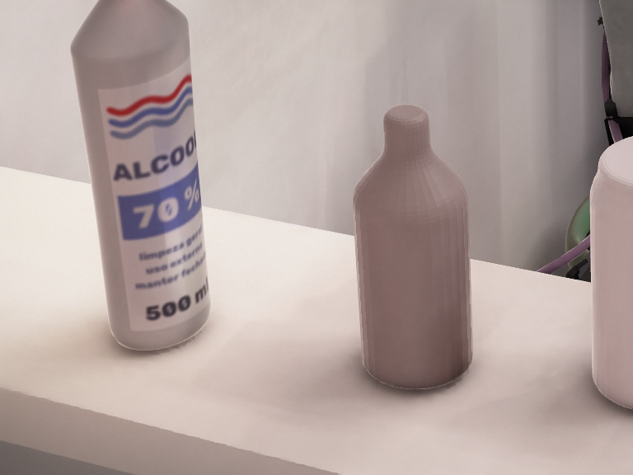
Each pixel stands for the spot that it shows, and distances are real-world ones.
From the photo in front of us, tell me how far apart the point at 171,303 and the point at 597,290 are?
268 mm

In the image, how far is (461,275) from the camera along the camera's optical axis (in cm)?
140.3

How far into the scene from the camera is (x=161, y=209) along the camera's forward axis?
1.438 m

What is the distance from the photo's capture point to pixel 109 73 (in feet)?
4.540

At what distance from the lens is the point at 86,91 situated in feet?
4.575

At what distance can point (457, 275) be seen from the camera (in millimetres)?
1400

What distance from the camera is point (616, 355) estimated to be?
4.537 ft

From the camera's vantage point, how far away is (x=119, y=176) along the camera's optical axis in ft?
4.657

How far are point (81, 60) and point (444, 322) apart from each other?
0.262 meters

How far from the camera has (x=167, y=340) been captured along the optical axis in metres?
1.481

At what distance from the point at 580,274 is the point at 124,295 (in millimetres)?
462

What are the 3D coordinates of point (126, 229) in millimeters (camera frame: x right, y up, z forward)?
(-114, 5, 1438)

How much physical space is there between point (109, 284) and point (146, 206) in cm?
6.4

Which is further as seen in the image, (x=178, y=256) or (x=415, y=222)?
(x=178, y=256)

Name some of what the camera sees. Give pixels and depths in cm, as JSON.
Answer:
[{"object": "brown bottle", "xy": [401, 245], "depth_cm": 137.8}, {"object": "grey alcohol bottle", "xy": [163, 226], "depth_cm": 144.4}]

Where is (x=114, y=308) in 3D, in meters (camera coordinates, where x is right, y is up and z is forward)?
(-0.125, -0.043, 1.474)

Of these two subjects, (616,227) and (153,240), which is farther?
(153,240)

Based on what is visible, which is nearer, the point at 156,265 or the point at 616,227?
the point at 616,227
